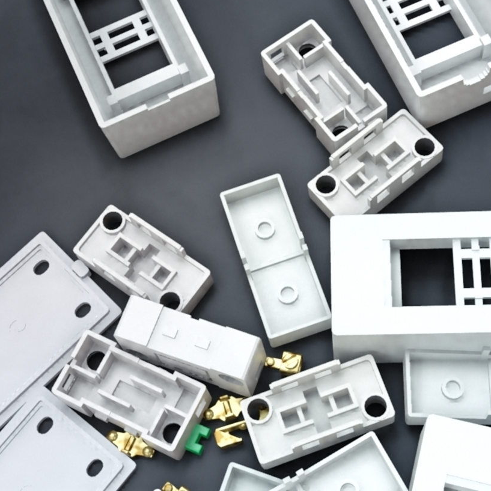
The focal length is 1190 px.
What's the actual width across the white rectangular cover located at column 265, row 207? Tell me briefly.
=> Probably around 0.7 inches.
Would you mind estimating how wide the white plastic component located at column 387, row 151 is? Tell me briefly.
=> Looks like 0.9 inches.
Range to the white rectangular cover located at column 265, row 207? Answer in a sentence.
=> The camera is 13.7 inches from the white rectangular cover located at column 265, row 207.
